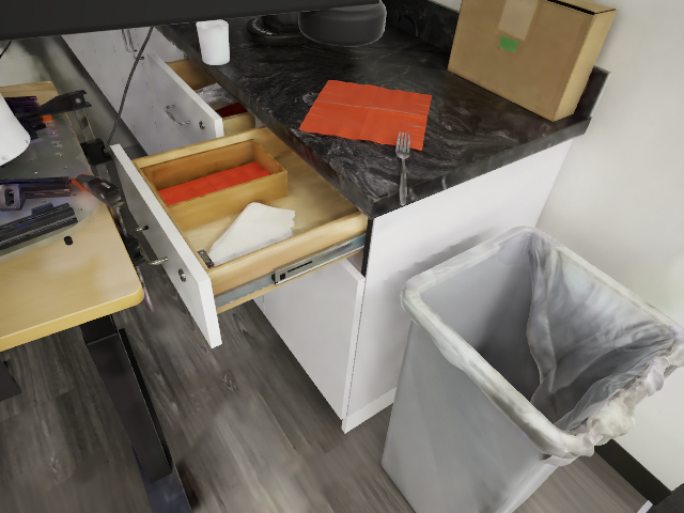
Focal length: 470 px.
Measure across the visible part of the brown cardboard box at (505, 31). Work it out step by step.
Real span ≈ 32.8 cm
Opposite edges: (459, 12), (592, 68)
Span in pixels = √((592 − 459)² + (68 − 12)²) = 144 px
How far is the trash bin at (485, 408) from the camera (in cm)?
76.4
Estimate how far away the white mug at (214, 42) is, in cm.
109.1
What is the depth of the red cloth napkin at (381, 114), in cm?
99.8
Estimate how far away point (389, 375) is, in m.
1.32
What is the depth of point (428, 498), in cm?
113.6
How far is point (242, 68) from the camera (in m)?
1.13
